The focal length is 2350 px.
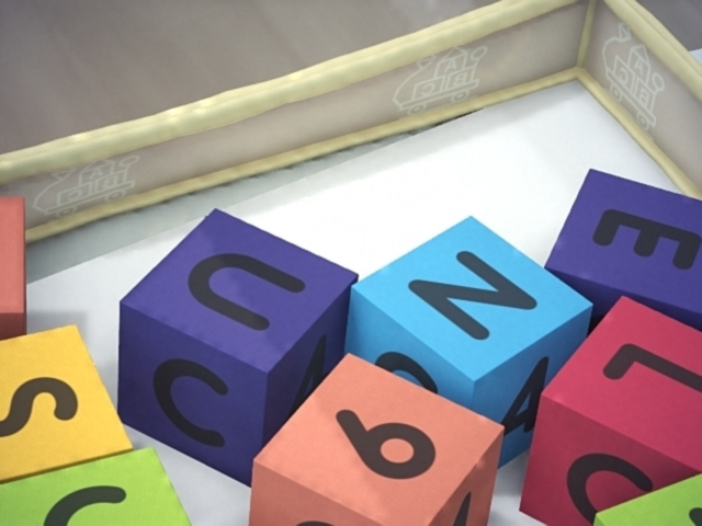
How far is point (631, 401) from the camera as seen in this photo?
25.33 inches

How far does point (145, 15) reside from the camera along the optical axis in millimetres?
2086

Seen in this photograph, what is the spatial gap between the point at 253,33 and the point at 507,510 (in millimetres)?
1437

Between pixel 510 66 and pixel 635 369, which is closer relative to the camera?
pixel 635 369

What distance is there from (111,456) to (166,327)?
51 mm

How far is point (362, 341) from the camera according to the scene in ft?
2.222

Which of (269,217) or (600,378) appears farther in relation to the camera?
(269,217)

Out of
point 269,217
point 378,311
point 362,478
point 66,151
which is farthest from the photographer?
point 269,217

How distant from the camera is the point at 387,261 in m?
0.750

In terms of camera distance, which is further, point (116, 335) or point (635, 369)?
point (116, 335)

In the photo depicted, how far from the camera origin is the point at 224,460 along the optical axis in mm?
673

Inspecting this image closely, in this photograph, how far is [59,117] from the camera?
77.61 inches

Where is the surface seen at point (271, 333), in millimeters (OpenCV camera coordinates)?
(-22, 20, 652)

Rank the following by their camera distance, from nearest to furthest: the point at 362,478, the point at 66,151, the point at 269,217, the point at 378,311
the point at 362,478
the point at 378,311
the point at 66,151
the point at 269,217

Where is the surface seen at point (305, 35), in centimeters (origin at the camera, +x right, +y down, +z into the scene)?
(-4.0, -20.1, 208.3)

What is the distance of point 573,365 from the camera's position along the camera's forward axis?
65.2cm

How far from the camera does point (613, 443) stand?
63.8 cm

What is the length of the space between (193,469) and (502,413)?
0.297 feet

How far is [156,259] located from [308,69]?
7.7cm

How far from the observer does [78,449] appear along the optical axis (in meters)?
0.614

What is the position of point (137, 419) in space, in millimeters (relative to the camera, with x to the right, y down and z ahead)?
(-62, 45, 684)

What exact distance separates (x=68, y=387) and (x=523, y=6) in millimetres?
236
